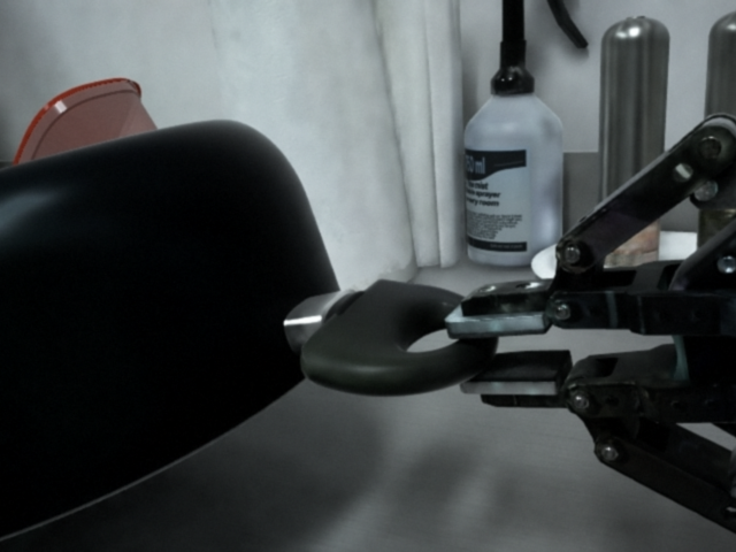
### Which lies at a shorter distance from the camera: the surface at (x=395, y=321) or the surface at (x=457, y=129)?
The surface at (x=395, y=321).

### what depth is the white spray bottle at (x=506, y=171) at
64.2 centimetres.

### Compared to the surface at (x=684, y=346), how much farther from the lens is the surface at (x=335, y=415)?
21.2 centimetres.

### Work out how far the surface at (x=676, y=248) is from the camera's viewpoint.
66.5 centimetres.

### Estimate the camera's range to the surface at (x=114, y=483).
21.8 centimetres.

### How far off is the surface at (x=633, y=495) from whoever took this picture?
31.3 centimetres.

